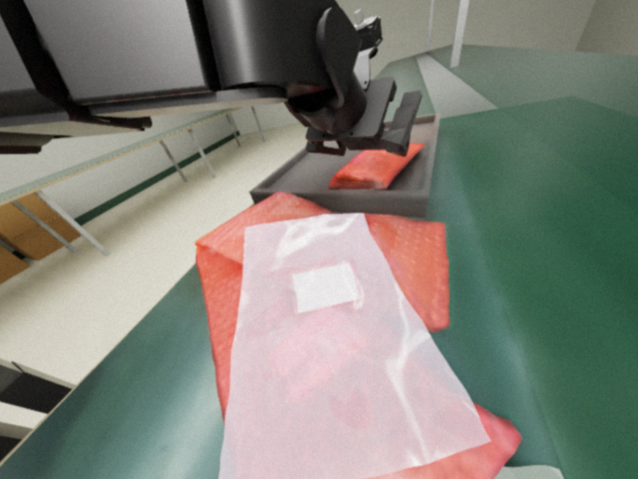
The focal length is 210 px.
Please determine how far apart the clear plastic bag seen at (340, 338) and the spot at pixel (220, 5) are. A rough figure will do.
Answer:
~9 inches.
What distance separates the clear plastic bag seen at (340, 338) from the camera? A rough figure will do.
Answer:
~7 inches.
Determine whether the spot at pixel (458, 25) or the spot at pixel (90, 67) is closer to the camera.
Answer:
The spot at pixel (90, 67).
How far from the camera would you say the spot at pixel (220, 5) is? A rough figure will do.
Answer:
~5 inches.
